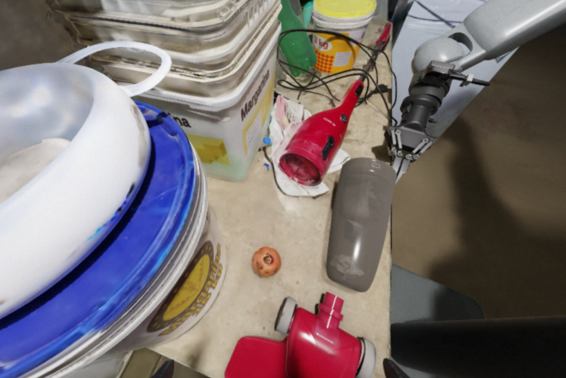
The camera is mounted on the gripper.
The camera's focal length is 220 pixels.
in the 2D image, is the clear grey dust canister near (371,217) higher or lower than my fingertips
higher
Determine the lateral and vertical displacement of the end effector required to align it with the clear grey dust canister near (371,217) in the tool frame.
167 millimetres to the right / 18 millimetres down
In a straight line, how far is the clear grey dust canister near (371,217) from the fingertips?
316 millimetres
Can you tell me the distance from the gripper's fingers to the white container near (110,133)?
167 millimetres
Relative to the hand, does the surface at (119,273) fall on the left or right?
left
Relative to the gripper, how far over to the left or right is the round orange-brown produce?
3 millimetres to the left
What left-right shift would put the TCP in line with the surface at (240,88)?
45 millimetres to the left
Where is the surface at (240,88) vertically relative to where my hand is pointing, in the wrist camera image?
183 millimetres up
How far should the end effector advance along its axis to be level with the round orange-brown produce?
279 millimetres
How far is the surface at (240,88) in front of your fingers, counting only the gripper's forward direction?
240 millimetres
